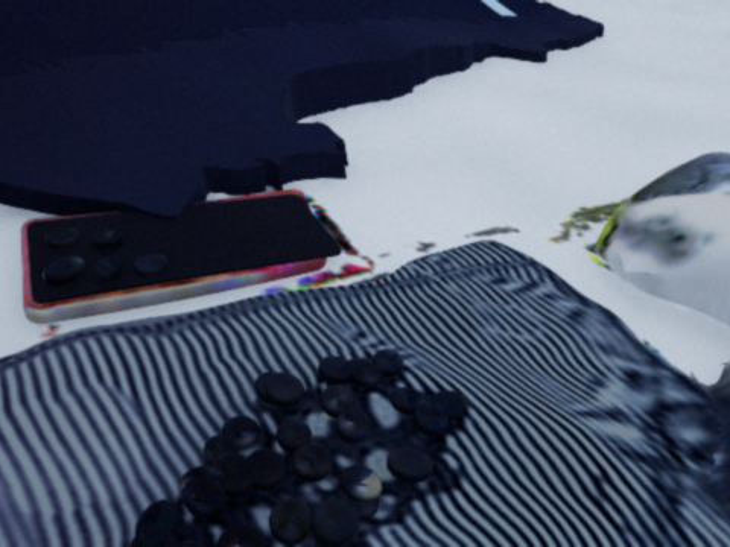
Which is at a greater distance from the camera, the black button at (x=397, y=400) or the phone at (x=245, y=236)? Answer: phone
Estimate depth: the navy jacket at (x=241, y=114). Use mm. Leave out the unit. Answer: 406
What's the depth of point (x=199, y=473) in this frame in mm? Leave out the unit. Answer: 200
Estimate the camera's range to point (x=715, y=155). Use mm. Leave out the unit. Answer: 397
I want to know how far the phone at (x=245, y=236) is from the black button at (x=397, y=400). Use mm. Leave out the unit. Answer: 136
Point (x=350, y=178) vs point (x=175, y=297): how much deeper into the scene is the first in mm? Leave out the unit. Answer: 123
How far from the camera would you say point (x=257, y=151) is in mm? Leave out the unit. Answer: 382
